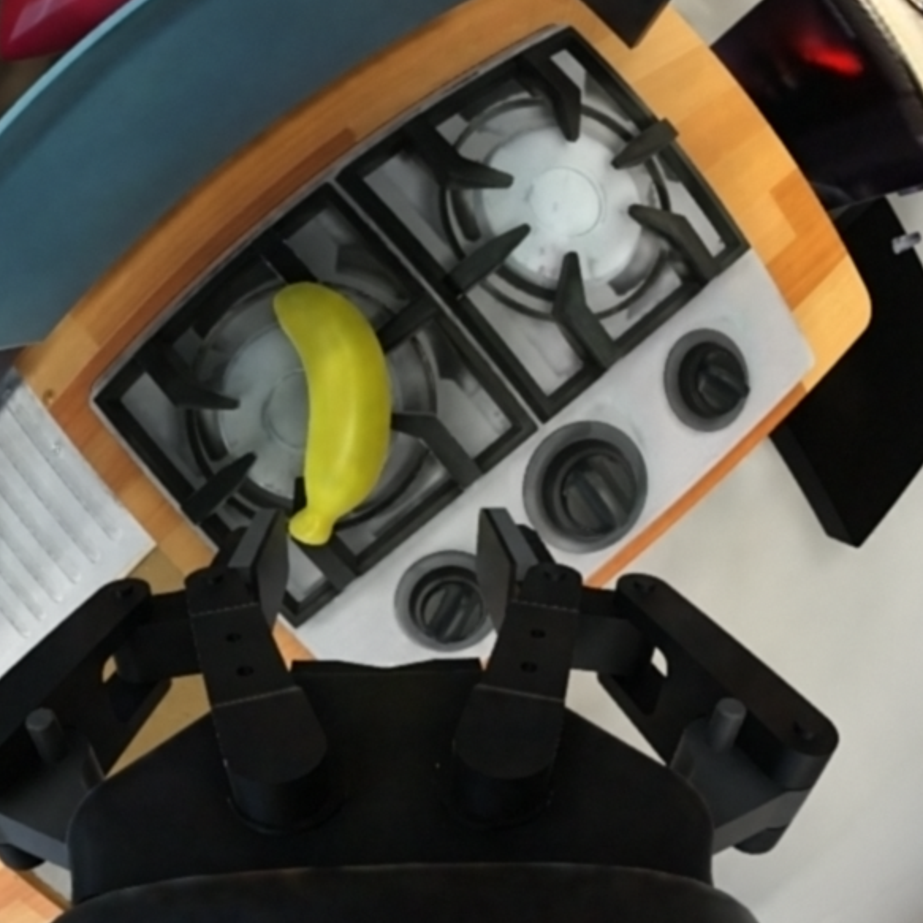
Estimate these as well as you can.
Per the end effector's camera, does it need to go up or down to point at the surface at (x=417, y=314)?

Up.

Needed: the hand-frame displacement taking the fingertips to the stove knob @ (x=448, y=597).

Right 2.8cm, down 5.6cm, forward 6.4cm.

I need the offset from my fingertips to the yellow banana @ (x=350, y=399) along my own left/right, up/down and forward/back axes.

Left 0.9cm, up 3.3cm, forward 4.0cm.

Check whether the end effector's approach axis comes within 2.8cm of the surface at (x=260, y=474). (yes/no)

No.

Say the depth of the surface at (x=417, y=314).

Around 20.5cm.

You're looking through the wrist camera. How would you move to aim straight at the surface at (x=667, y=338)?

Right 13.0cm, up 5.3cm.

